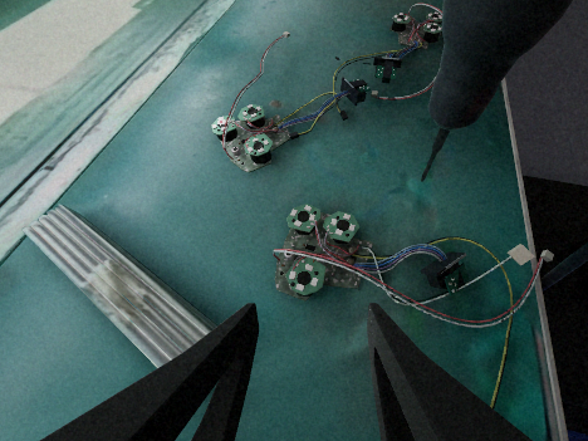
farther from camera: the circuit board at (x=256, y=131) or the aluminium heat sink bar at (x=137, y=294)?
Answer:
circuit board
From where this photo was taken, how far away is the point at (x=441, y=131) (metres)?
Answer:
0.099
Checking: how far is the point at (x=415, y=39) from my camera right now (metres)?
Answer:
0.244
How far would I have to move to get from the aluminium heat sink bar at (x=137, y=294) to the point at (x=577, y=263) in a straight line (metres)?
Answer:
0.221
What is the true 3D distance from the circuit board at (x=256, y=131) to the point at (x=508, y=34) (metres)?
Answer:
0.169
